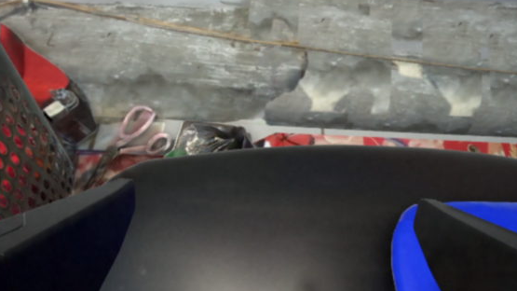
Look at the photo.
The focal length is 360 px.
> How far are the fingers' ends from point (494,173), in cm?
27.9
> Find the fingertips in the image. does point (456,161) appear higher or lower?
higher
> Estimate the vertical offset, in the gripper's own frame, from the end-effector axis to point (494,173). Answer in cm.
6.9 down
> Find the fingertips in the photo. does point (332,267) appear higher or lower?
lower
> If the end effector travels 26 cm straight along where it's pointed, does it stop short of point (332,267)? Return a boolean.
false
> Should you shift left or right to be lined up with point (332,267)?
right
